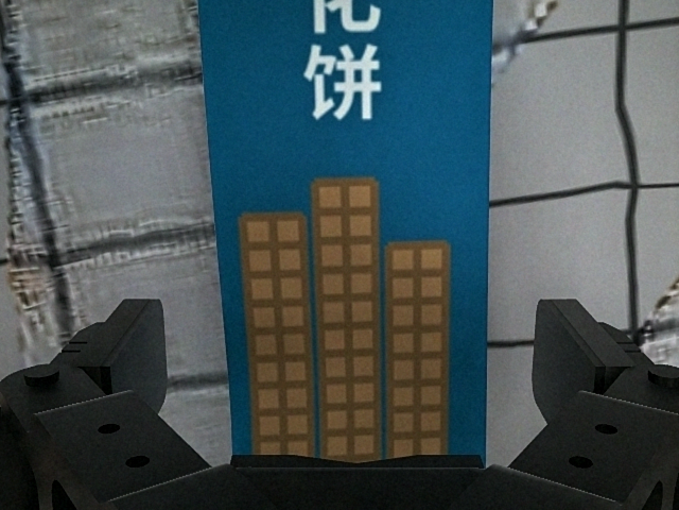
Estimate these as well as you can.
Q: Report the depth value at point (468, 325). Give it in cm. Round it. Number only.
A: 15
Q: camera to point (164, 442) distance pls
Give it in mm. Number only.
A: 89
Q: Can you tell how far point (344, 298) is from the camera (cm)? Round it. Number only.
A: 15
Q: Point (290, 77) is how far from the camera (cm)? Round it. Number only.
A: 14
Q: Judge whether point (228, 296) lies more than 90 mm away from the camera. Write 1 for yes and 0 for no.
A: 1
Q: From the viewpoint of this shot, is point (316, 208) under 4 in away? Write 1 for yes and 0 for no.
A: 0
